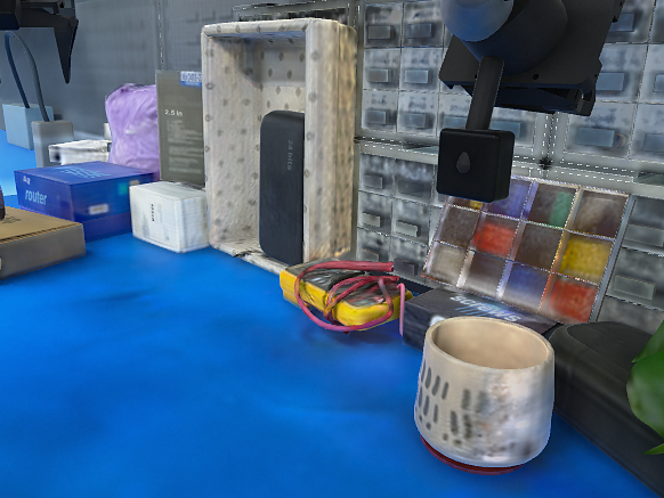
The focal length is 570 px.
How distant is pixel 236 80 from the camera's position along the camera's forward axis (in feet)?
2.910

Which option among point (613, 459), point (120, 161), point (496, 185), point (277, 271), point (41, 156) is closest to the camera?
point (496, 185)

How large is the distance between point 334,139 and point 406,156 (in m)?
0.096

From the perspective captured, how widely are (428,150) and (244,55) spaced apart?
0.349m

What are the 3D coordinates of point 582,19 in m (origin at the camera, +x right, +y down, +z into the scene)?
(0.146, -0.134, 0.333)

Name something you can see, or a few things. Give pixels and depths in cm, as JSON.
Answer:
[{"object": "clear parts box", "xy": [528, 249], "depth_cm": 57.7}, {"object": "brown cardboard box", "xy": [5, 253], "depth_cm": 77.6}, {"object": "small white box", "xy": [166, 213], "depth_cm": 90.6}, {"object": "yellow multimeter", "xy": [361, 313], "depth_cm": 60.5}, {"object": "beige mug", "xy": [505, 411], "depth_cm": 39.8}]

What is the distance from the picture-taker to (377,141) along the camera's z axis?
0.757 m

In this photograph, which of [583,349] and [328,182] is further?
[328,182]

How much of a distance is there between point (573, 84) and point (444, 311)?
0.988ft

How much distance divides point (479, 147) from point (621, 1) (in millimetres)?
116

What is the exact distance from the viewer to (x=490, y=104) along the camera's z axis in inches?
13.36

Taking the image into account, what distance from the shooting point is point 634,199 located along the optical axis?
0.535m

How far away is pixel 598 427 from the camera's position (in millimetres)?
443

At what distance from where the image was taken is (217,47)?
0.849 m

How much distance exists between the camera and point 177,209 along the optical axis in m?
0.888

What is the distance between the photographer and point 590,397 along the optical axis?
17.64 inches

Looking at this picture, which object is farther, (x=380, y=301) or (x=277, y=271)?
(x=277, y=271)

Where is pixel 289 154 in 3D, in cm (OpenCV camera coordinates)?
(-5.7, -12.6, 75.9)
